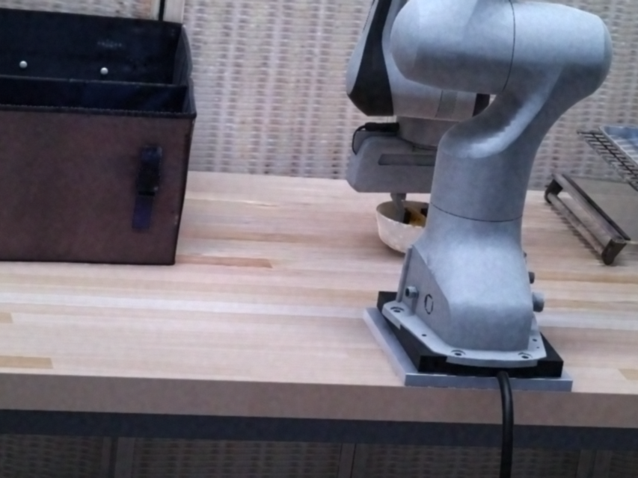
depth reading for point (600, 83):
2.64 metres
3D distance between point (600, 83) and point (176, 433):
0.63 metres
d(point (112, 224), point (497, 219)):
0.49 metres
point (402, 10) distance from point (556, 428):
0.53 metres
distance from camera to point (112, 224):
2.84 metres
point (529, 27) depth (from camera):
2.60 metres
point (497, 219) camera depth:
2.66 metres
